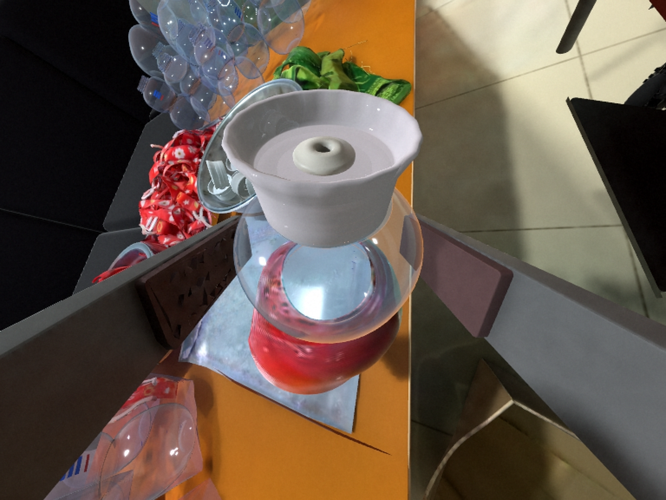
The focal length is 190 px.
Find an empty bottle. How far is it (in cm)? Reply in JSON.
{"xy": [203, 39], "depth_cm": 34.4}
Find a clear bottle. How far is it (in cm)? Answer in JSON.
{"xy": [392, 257], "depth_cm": 5.8}
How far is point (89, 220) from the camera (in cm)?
85.0
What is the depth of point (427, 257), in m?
0.070
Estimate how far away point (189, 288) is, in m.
0.051
